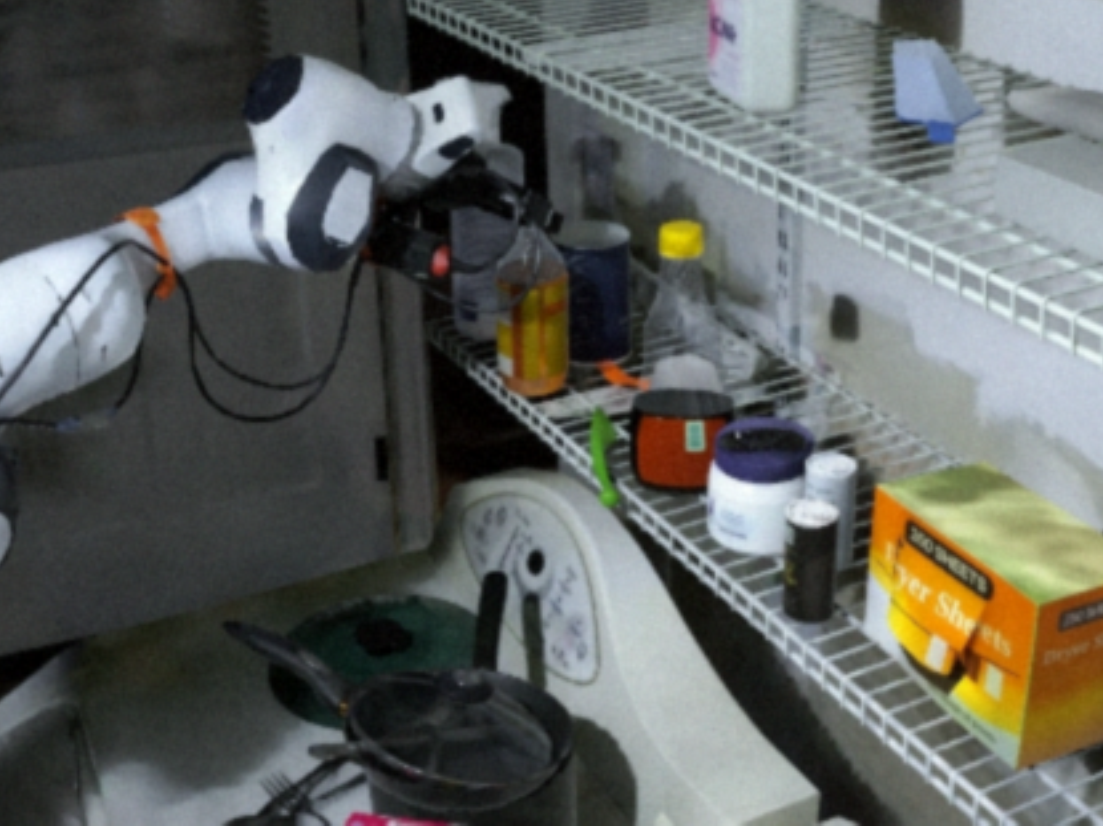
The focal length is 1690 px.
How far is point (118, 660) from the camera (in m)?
1.829
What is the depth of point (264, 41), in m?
2.847
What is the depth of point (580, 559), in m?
1.757
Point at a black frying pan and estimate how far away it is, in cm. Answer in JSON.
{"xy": [431, 798], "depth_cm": 140.2}
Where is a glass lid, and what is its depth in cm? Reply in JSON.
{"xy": [450, 705], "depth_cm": 147.6}
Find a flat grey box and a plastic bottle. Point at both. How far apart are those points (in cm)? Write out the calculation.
Flat grey box: at (1099, 213), depth ≈ 102.2 cm
Plastic bottle: at (687, 389), depth ≈ 148.4 cm
Difference across the image ≈ 27.0 cm
Depth difference = 148.4 − 102.2 = 46.2 cm
Straight-line distance = √(difference across the image² + depth difference²) = √(27.0² + 46.2²) = 53.5 cm
